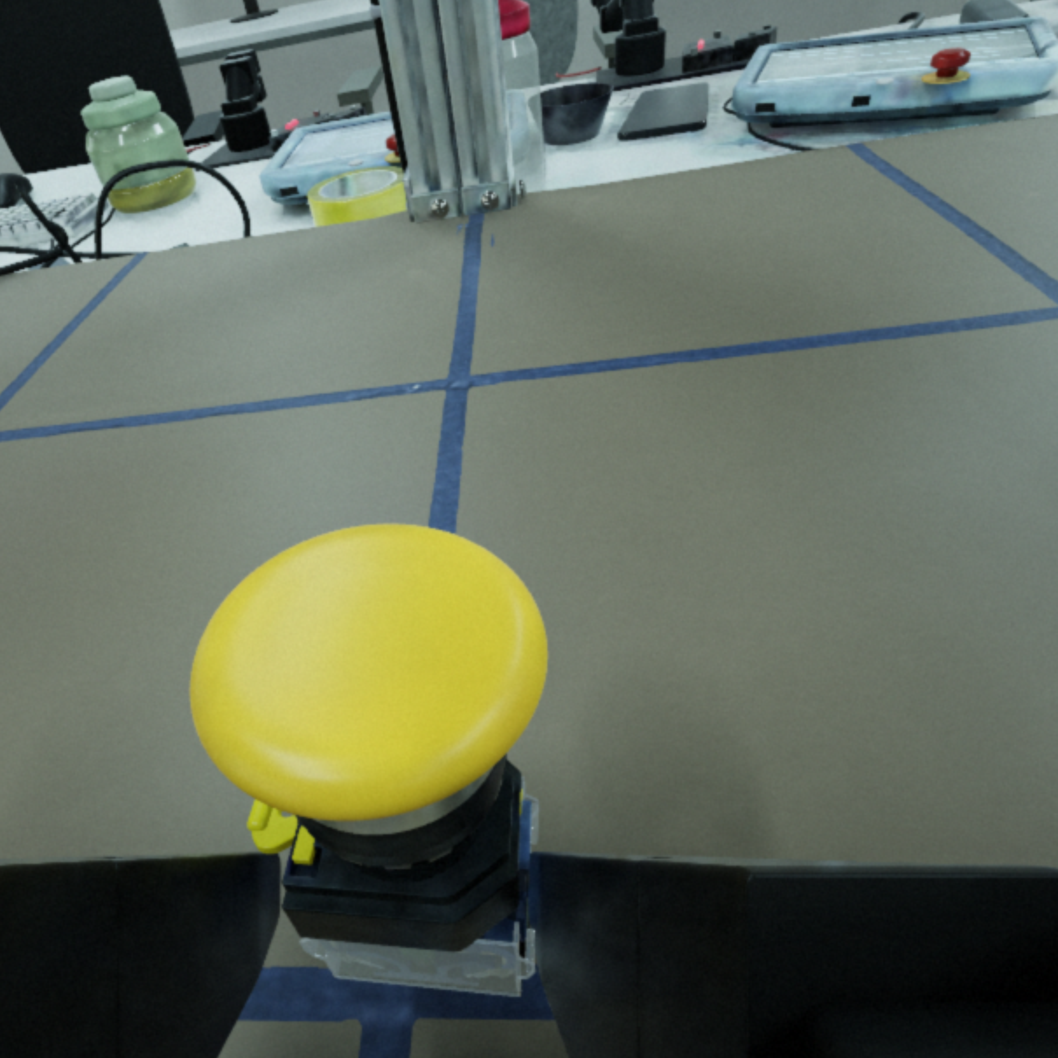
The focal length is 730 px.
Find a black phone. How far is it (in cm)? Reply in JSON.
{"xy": [651, 118], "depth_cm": 83.9}
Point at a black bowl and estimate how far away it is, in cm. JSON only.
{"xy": [586, 116], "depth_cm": 81.7}
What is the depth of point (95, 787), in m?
0.194
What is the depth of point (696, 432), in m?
0.265
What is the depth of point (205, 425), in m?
0.329
